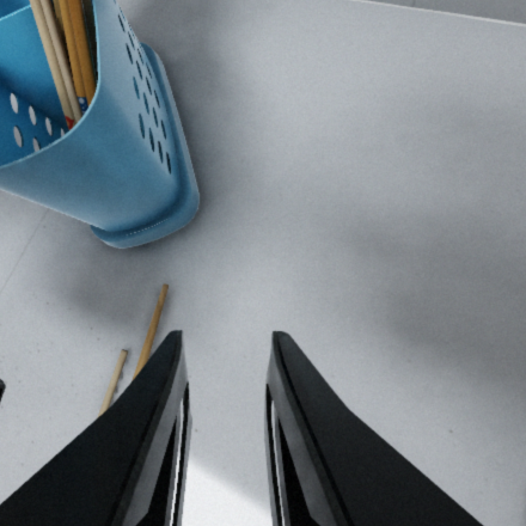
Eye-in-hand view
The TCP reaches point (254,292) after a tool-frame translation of 2 centimeters right, 8 centimeters down and 13 centimeters forward.
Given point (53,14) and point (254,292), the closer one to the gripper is point (254,292).
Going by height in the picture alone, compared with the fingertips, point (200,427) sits lower.
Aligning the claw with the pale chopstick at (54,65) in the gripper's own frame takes 9 centimeters left and 5 centimeters up.
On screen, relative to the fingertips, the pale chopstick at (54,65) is higher.
